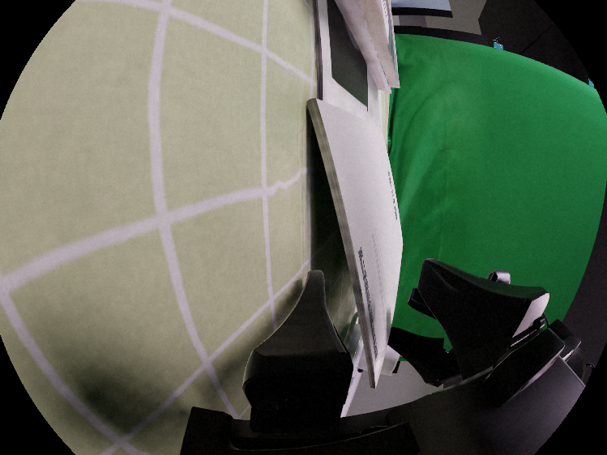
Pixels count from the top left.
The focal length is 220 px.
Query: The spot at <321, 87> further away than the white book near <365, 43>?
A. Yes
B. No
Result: B
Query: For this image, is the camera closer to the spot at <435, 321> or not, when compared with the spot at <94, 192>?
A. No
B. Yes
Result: A
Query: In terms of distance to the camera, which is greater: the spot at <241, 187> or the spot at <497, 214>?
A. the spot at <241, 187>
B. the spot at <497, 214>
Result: B
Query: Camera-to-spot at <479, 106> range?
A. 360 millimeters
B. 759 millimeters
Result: A
